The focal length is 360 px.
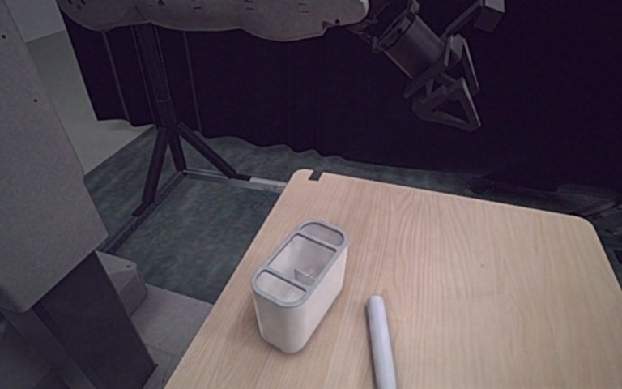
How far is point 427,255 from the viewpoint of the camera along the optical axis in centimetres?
62.7

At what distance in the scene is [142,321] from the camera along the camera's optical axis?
951 mm

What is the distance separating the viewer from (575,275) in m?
0.594

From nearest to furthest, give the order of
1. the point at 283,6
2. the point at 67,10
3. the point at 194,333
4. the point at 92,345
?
the point at 283,6
the point at 67,10
the point at 92,345
the point at 194,333

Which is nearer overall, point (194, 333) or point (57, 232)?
point (57, 232)

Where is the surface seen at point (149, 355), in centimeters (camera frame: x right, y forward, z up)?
(-36.9, 82.6, -36.8)

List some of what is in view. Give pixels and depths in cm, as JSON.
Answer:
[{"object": "white toothbrush", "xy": [377, 309], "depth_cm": 51.4}, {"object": "toothbrush holder", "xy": [298, 327], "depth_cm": 44.7}]

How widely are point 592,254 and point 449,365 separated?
36.6 cm

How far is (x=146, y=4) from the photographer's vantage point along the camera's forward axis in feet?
1.652

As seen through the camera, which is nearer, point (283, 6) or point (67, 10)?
point (283, 6)

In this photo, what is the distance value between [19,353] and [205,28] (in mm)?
717

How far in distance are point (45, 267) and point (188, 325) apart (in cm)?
49.4

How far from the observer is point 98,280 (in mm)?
633

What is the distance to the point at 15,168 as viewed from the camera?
0.447 m

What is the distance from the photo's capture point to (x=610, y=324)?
52.3cm

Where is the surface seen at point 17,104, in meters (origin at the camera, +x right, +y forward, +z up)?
(-0.353, 0.435, 0.108)

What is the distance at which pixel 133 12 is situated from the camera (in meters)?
0.533

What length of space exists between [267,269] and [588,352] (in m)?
0.449
